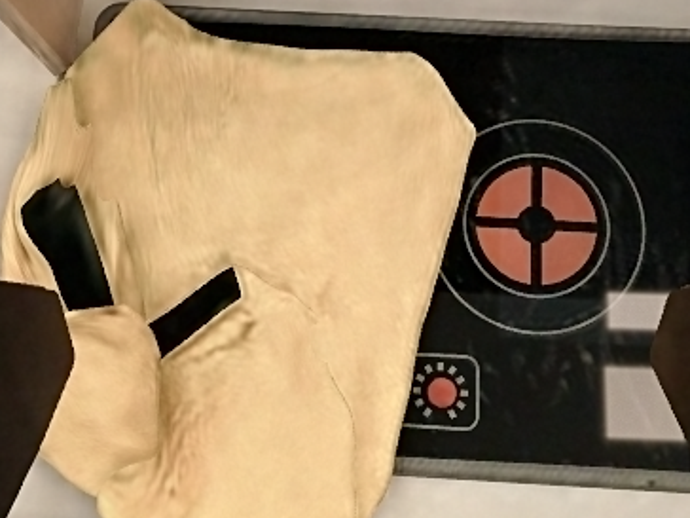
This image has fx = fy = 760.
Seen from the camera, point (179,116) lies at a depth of 12.6 in.
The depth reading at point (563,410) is 12.0 in.
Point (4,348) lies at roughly 3.0 in from the camera.
